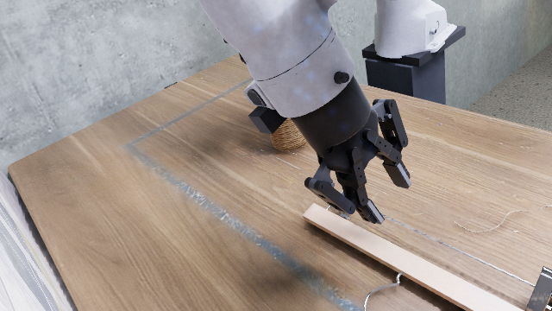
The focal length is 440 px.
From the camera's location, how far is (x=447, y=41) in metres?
1.082

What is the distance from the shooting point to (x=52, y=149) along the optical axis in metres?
1.121

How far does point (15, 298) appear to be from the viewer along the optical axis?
0.237 m

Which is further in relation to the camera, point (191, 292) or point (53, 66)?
point (53, 66)

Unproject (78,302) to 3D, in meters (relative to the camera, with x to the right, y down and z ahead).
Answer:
(-0.289, 0.215, 0.647)

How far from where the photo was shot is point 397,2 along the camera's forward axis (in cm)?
100.7

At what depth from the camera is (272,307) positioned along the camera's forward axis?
1.843 feet

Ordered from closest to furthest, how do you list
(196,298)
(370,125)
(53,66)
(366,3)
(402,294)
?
(370,125) → (402,294) → (196,298) → (53,66) → (366,3)

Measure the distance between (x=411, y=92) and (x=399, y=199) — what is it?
0.485 metres

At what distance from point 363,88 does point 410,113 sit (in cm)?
16.5

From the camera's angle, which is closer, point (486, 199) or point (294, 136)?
point (486, 199)

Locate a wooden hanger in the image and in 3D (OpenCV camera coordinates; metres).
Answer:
[397,257], at (0.151, 0.128, 0.552)

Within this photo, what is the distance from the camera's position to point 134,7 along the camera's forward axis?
1174 mm

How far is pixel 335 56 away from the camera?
391mm

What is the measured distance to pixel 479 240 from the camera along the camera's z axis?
1.887 ft

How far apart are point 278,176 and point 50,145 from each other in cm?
68.4

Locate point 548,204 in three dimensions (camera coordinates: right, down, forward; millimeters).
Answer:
(370, 66, 599)

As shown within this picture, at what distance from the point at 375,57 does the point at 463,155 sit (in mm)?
473
